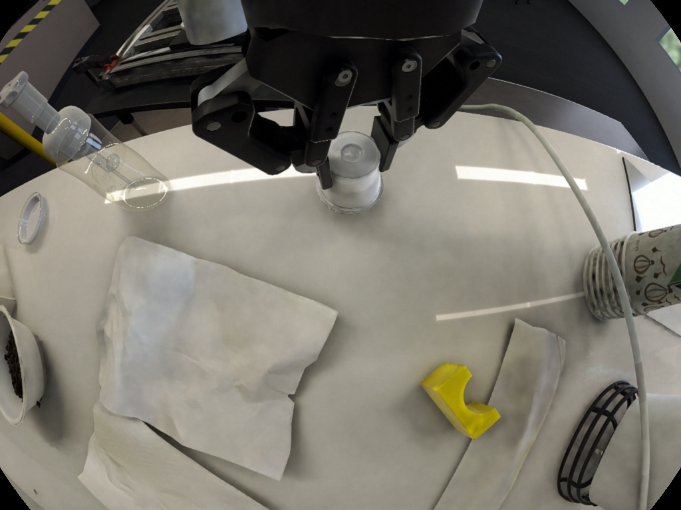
Prompt: Compare the white power cord at pixel (626, 301) with pixel (490, 85): which one is closer to the camera?
[1] pixel (490, 85)
[2] the white power cord at pixel (626, 301)
Response: 2

Prompt: Please compute the straight-line distance between the white power cord at pixel (626, 301) and the white paper strip at pixel (537, 346).
[1] 4.8 cm
[2] 2.5 cm
[3] 1.2 cm
[4] 9.5 cm
Response: 4

Prompt: the depth at pixel (320, 228)?
[1] 42.4 cm
[2] 22.7 cm
[3] 6.5 cm
[4] 12.2 cm
Response: 2

Prompt: Could you estimate how far pixel (341, 325) is from the camera?
[1] 3.2 cm
[2] 21.1 cm
[3] 5.9 cm
[4] 11.2 cm
Response: 2

Prompt: How far off is the clear pump bottle at pixel (124, 167) from whoever took this picture?
[1] 8.7 cm
[2] 17.1 cm
Response: 2

Prompt: Give the depth of the white paper strip at pixel (537, 346) relative to the camera.
[1] 66.1 cm
[2] 35.8 cm
[3] 19.4 cm
Response: 3

Prompt: Using depth, how far is the clear pump bottle at pixel (124, 167) from pixel (341, 325)?
[1] 14.6 cm
[2] 22.3 cm
Response: 2

Prompt: is pixel (130, 263) closer than 8 cm to the camera
[1] Yes
[2] No
Response: 2

